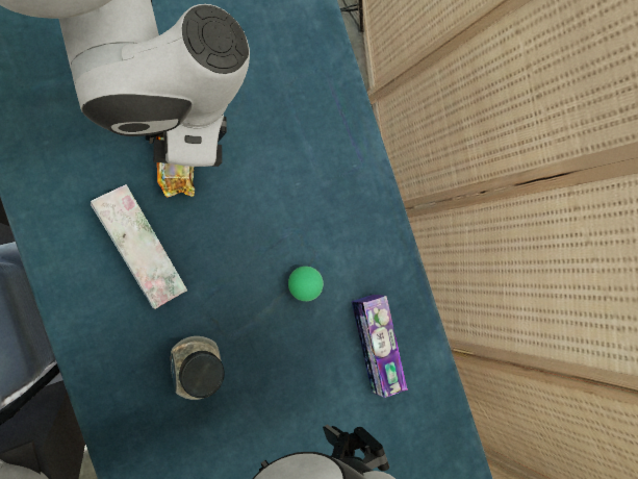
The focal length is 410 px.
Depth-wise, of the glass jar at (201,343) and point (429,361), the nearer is the glass jar at (201,343).
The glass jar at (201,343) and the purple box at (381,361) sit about 0.351 meters from each other.
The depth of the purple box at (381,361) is 0.804 meters.
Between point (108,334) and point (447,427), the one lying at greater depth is point (447,427).
